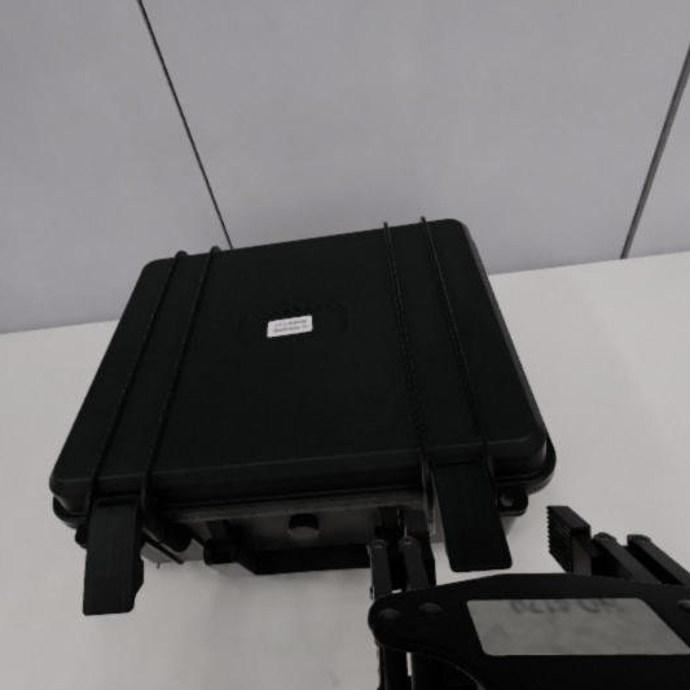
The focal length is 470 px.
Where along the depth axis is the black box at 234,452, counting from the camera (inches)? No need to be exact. 10 inches
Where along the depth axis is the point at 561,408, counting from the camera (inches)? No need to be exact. 15 inches
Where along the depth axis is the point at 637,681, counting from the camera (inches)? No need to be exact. 4 inches
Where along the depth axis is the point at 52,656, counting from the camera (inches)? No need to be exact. 12 inches
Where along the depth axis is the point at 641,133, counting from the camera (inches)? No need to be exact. 16 inches
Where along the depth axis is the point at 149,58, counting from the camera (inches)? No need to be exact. 14 inches
